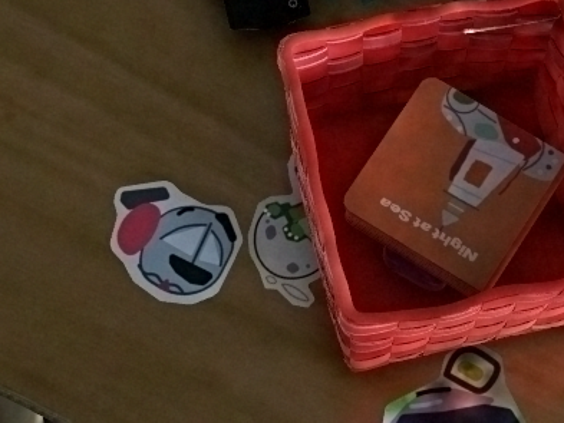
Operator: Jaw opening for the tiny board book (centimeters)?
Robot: Roughly 7.3 centimetres
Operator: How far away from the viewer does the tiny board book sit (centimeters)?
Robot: Roughly 113.6 centimetres
